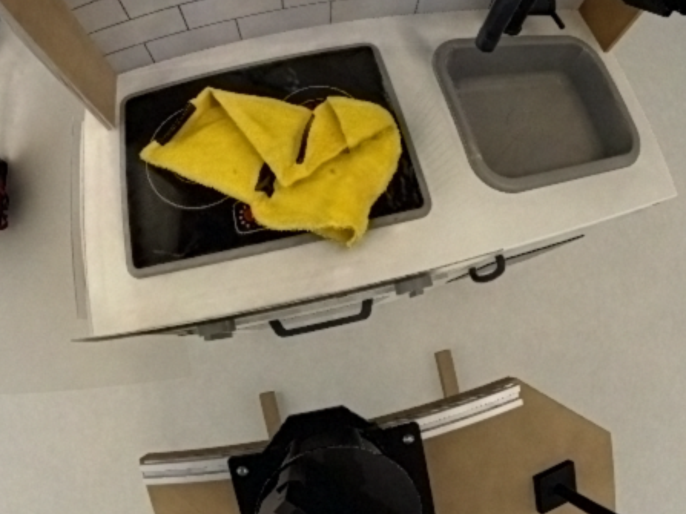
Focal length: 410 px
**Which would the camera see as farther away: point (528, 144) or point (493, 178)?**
point (528, 144)

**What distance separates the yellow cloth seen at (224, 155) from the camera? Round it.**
0.34 meters

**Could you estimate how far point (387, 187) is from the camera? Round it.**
0.35 meters

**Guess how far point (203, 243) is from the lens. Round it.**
0.34 meters

